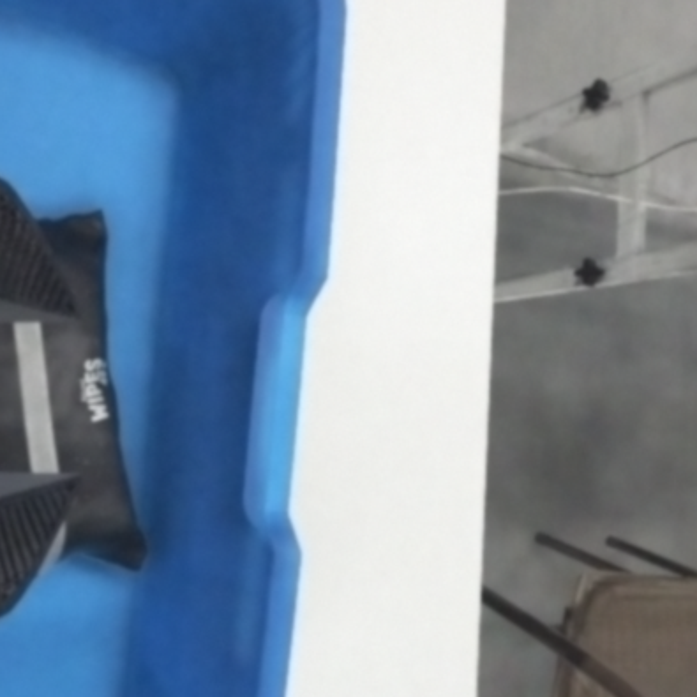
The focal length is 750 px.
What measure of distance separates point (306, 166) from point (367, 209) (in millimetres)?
114

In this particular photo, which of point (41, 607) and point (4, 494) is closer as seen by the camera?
point (4, 494)

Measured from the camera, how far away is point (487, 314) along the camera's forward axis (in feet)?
1.329

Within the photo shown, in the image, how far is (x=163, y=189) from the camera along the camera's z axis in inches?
11.77

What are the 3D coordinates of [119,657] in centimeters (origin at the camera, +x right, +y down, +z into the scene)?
(-8.8, 11.9, 27.6)

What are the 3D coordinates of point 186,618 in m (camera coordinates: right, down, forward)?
(-0.057, 0.095, 0.254)

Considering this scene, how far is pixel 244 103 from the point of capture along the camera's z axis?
0.907 ft

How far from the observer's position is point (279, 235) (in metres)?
0.255

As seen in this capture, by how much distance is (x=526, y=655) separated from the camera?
1.508 meters

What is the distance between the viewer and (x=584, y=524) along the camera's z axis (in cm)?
163.1

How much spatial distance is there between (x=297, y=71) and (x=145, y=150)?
0.241 ft

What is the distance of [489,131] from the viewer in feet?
1.352

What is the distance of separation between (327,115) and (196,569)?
6.29 inches

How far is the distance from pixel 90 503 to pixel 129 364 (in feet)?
0.216

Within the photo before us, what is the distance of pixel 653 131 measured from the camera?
183.2cm

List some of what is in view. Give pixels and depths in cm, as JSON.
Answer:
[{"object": "chair", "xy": [660, 660], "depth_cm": 104.6}]

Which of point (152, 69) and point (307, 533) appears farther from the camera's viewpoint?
point (307, 533)

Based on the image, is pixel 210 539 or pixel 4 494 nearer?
pixel 4 494
